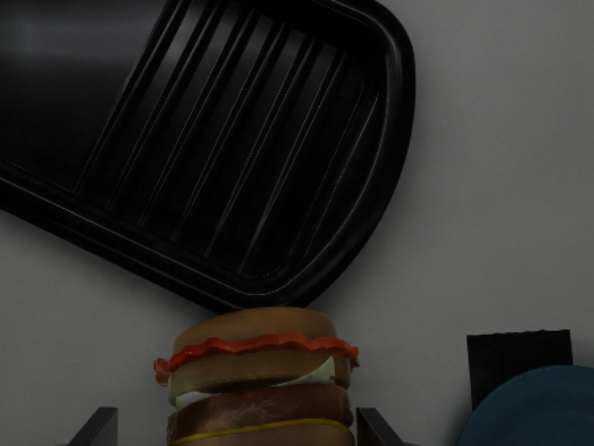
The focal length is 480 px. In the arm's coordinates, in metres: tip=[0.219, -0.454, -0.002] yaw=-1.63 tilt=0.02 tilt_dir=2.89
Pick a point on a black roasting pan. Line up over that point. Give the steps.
Black roasting pan: at (241, 111)
Spot straight below the gripper: (239, 413)
Gap right in the image ≈ -0.001 m
Gap up in the image ≈ 0.131 m
Image right, in the arm's axes = (cos(yaw), sin(yaw)) = (cos(-1.63), sin(-1.63)) = (-0.059, -0.998)
Image up, in the arm's axes = (-sin(yaw), cos(yaw)) = (0.998, -0.059)
Move = gap right * image right + gap up * image up = -0.001 * (-0.059, -0.998) + 0.131 * (0.998, -0.059) = (0.131, -0.007) m
Goal = tip + move = (0.219, -0.454) + (0.131, -0.007) = (0.350, -0.461) m
Length of the move = sqrt(0.131^2 + (-0.007)^2) = 0.131 m
Lined up to begin with (within 0.02 m)? 0.131 >= 0.02, so no
